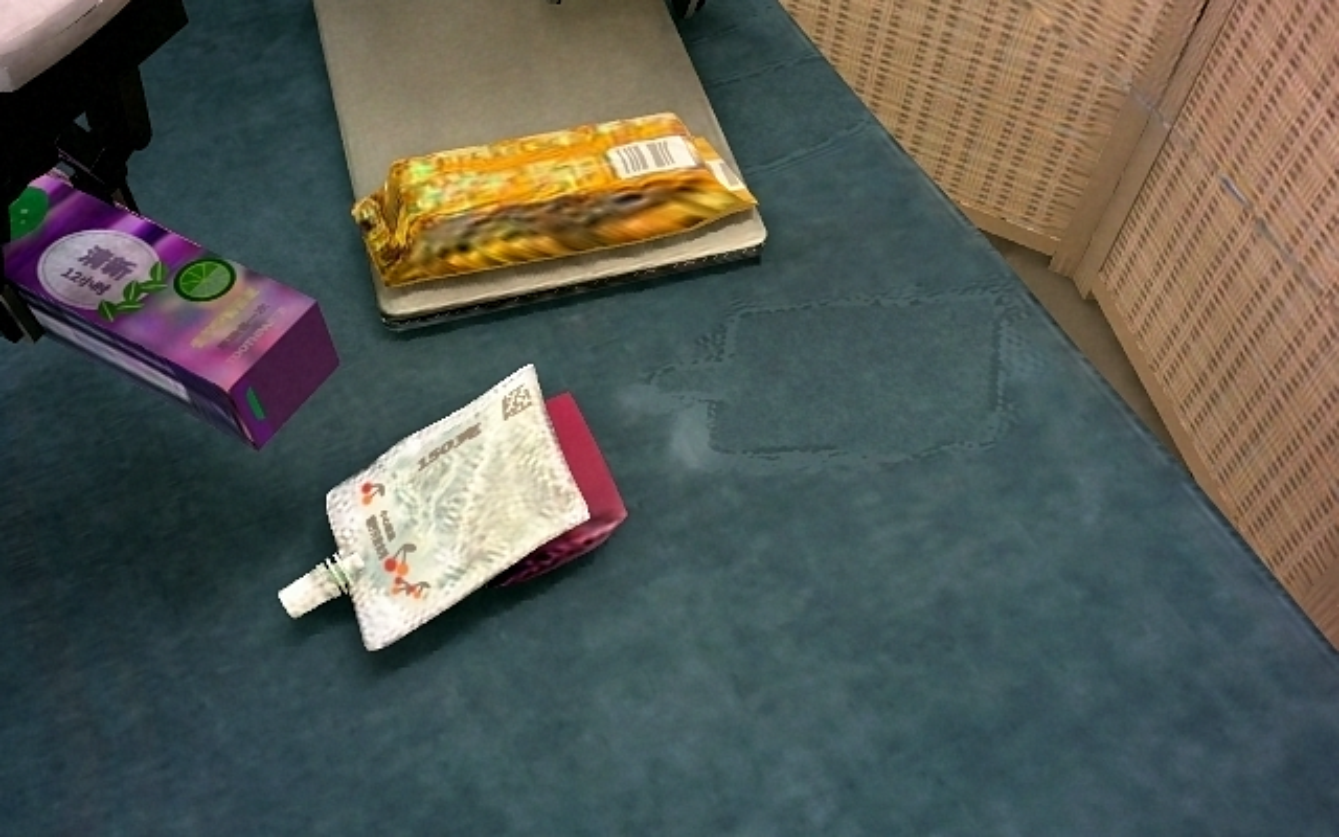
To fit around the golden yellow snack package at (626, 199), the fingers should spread 6.6 centimetres.
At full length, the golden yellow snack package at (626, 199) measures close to 20.2 centimetres.
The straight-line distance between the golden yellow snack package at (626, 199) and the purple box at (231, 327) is 22.7 centimetres.
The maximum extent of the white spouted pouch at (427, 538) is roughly 14.3 centimetres.
